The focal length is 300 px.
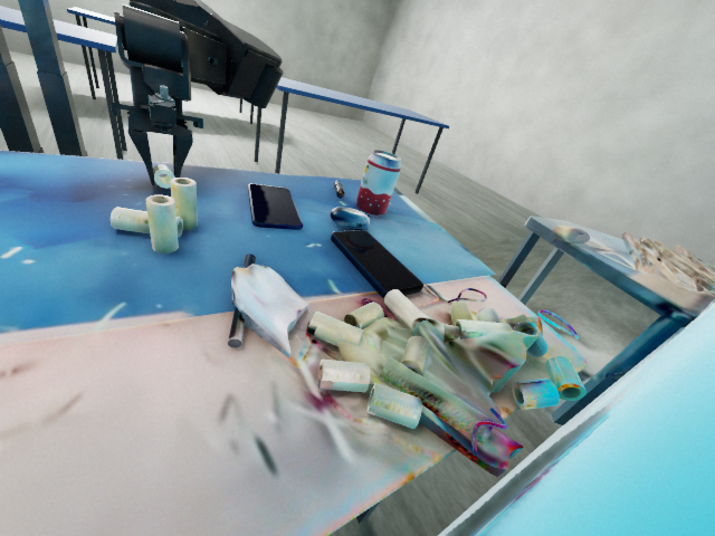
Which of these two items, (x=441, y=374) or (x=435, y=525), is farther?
(x=435, y=525)

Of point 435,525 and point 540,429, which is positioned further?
point 540,429

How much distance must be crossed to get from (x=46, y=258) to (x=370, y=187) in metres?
0.445

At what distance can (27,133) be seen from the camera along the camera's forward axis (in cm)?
75.2

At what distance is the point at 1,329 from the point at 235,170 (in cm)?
45.1

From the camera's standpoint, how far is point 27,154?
1.456 feet

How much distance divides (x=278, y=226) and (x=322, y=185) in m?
0.243

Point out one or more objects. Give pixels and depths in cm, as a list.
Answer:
- black smartphone [272, 200]: 51.3 cm
- thin dark pen [238, 335]: 26.2 cm
- pale short cylinder [339, 332]: 28.3 cm
- crushed white packet [263, 294]: 30.2 cm

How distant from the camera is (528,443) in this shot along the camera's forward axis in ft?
3.726

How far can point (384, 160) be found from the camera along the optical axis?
529 millimetres

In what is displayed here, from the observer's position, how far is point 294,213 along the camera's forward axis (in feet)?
1.619

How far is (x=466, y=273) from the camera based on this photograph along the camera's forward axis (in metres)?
0.493

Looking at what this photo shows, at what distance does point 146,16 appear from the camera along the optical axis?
35.6 centimetres

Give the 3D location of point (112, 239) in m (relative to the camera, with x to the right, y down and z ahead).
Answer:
(-0.280, -0.032, 0.338)

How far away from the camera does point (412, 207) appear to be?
0.696 metres

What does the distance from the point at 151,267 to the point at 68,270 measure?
6.6 centimetres

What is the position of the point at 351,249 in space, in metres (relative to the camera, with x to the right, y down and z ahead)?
(-0.009, -0.027, 0.434)
